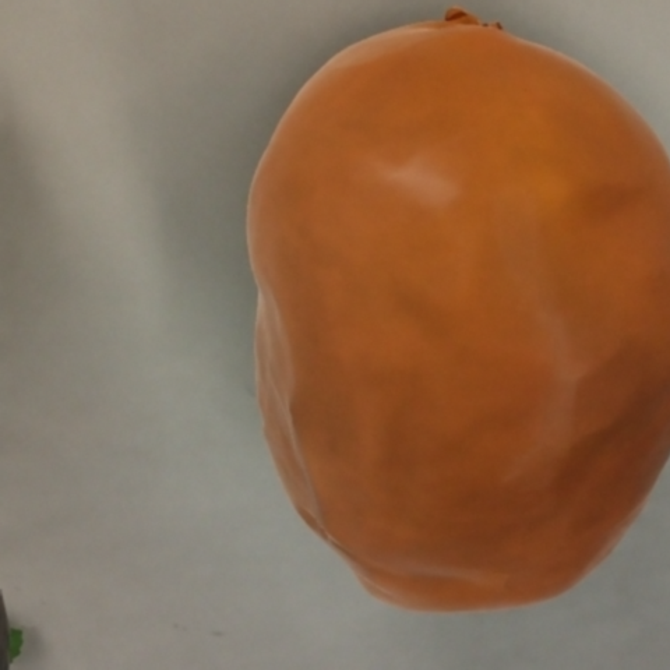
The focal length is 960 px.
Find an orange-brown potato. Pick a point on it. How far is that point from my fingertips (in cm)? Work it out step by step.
Where the fingertips would meet: at (477, 564), depth ≈ 9.2 cm
Orange-brown potato: at (504, 249), depth ≈ 10.3 cm
Ahead = object depth - fingertip depth = 10.3 - 9.2 = 1.1 cm
Right of the fingertips ≈ 0.3 cm
Down from the fingertips ≈ -3.1 cm
Total distance = √(ahead² + right² + down²) = √(1.1² + 0.3² + (-3.1)²) = 3.3 cm
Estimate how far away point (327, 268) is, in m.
0.107
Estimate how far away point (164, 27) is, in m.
0.136
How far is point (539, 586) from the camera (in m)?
0.137
